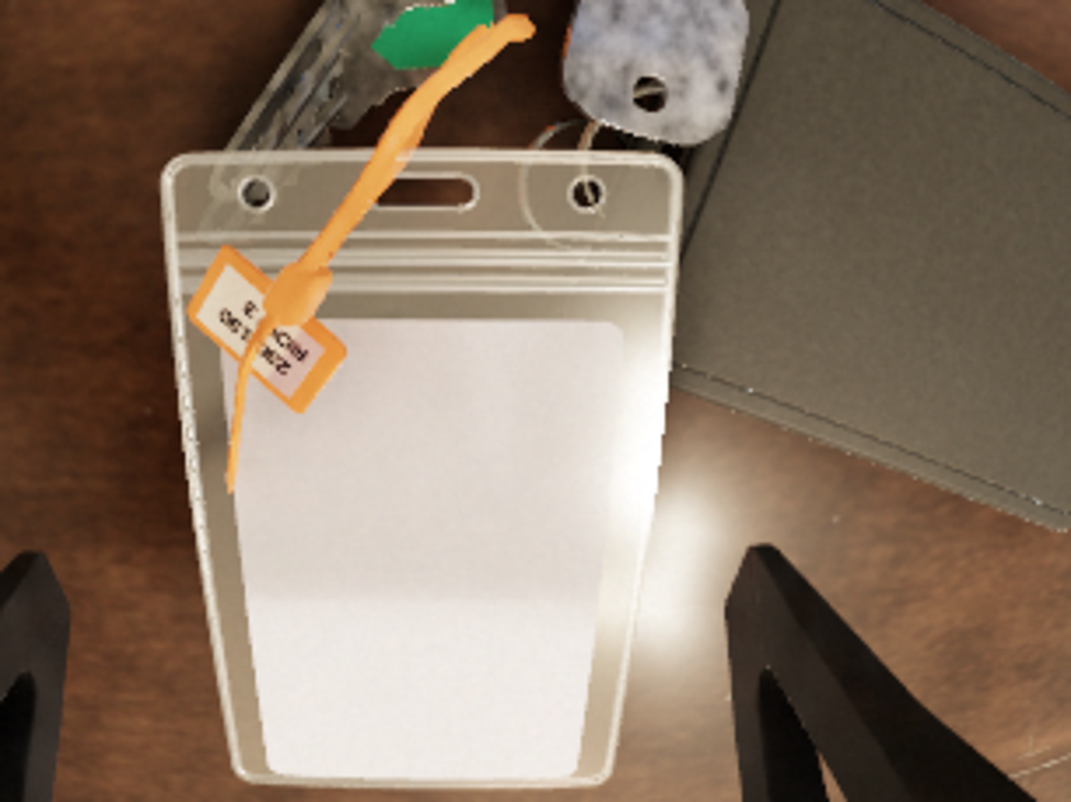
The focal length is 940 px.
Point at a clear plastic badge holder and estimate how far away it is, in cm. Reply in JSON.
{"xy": [376, 590], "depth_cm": 13.7}
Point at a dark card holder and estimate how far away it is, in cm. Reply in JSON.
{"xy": [967, 264], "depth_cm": 12.1}
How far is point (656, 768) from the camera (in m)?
0.15
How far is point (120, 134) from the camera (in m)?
0.12
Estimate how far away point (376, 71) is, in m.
0.12
